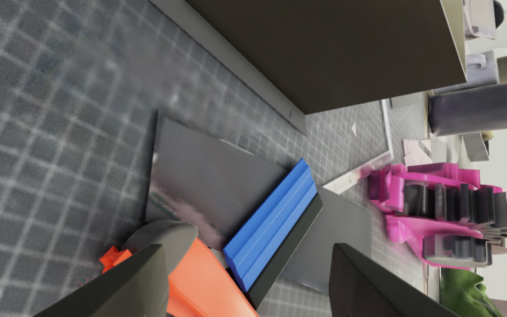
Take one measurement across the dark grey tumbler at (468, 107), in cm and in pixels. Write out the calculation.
True size ≈ 7.4 cm
Opposite edges: (466, 89), (471, 133)
Size in the image = √((471 - 466)² + (133 - 89)²) = 44 px
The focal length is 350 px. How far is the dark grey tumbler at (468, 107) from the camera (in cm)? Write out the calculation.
Distance = focal length × true size / size in the image = 350 × 7.4 / 44 = 58.9 cm
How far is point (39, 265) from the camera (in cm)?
11.8
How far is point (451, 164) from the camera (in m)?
0.398
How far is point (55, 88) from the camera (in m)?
0.127
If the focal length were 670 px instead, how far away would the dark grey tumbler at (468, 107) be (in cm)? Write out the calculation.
Distance = focal length × true size / size in the image = 670 × 7.4 / 44 = 112.7 cm
